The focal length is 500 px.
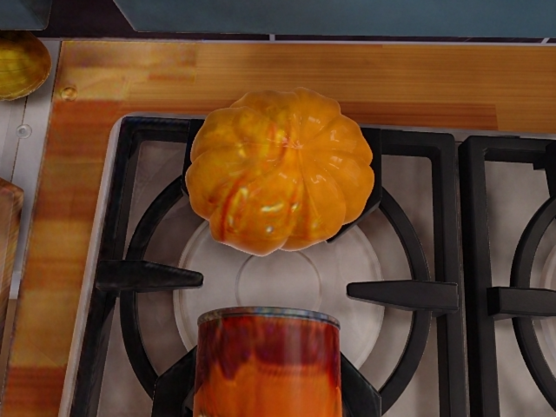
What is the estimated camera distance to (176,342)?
0.191 m

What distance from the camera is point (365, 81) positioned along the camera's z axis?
0.239 m

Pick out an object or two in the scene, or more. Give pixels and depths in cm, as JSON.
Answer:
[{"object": "orange toy pumpkin", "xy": [307, 167], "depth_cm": 15.3}]

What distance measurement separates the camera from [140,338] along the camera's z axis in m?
0.179

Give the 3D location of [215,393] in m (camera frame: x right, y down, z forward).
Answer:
(-0.017, 0.050, 0.135)

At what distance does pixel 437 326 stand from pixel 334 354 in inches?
2.53

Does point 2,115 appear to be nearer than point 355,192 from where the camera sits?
No

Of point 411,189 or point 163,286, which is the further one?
point 411,189

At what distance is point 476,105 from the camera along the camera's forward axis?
234 millimetres

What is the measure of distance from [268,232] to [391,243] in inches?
2.73

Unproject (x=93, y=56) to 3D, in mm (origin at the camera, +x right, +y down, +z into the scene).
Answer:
(-90, -74, 244)

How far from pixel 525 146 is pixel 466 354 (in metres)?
0.087

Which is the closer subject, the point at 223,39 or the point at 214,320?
the point at 214,320

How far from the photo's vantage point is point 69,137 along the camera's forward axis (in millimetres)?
231

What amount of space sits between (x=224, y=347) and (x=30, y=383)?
0.356ft

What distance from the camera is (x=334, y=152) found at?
0.156 m

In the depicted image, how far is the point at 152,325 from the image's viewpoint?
193 millimetres

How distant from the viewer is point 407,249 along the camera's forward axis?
0.187 m
